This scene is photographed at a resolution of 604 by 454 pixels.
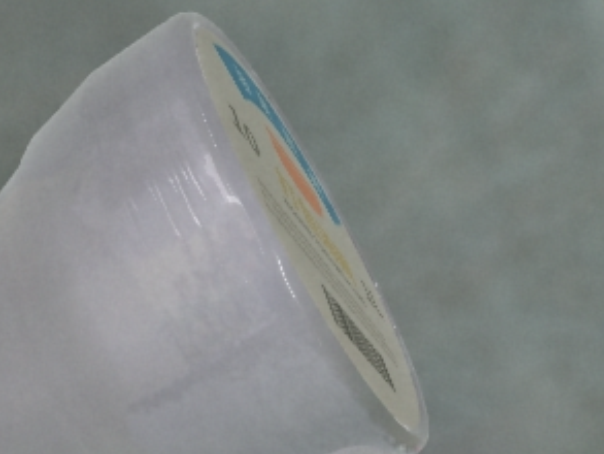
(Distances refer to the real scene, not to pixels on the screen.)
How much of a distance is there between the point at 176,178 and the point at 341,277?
2.91 inches

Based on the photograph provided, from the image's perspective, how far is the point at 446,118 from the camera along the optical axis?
376mm

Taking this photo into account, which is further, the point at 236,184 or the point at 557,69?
the point at 557,69

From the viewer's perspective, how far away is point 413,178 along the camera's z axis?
39.8cm

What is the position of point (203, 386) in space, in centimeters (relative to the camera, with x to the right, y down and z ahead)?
(-2.2, 3.6, 16.4)

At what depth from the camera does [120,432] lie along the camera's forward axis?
175 millimetres

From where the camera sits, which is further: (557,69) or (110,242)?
(557,69)

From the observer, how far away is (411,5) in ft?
1.071

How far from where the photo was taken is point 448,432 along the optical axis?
612 mm

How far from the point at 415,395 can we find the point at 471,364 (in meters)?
0.318

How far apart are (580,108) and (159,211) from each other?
0.943ft

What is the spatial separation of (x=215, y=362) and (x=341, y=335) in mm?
32

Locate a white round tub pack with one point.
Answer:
(176, 333)

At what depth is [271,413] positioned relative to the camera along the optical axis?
168mm

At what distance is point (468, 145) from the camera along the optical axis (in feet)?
1.286

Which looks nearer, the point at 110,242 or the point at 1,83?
the point at 110,242

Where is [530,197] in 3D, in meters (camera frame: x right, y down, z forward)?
(0.119, -0.014, 0.432)

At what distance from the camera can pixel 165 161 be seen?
0.164 m
